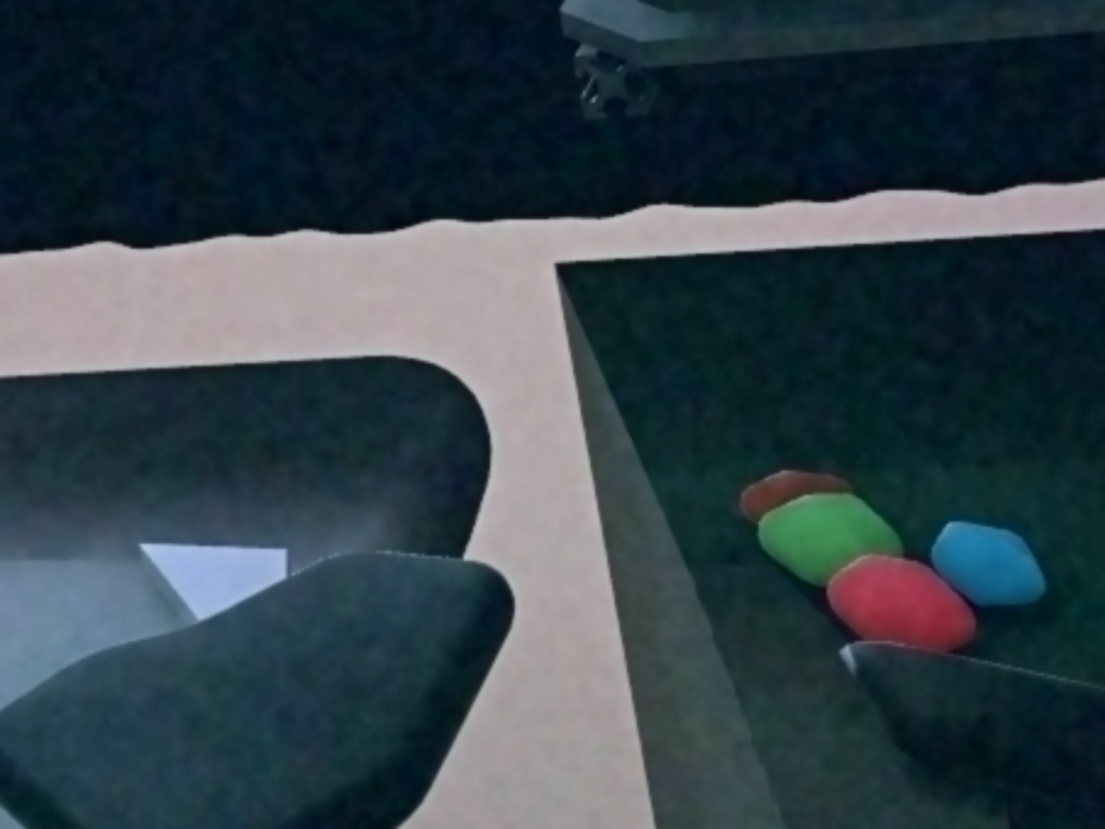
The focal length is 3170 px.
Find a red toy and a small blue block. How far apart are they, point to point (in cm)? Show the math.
Red toy: pixel (923, 605), depth ≈ 99.5 cm
Small blue block: pixel (996, 564), depth ≈ 101.8 cm
Offset in the image plane ≈ 3.0 cm
Depth offset = 101.8 − 99.5 = 2.3 cm
Distance = √(offset in the image plane² + depth offset²) = √(3.0² + 2.3²) = 3.8 cm
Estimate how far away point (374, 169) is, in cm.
213.5
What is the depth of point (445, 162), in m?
2.13
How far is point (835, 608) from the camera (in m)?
1.03
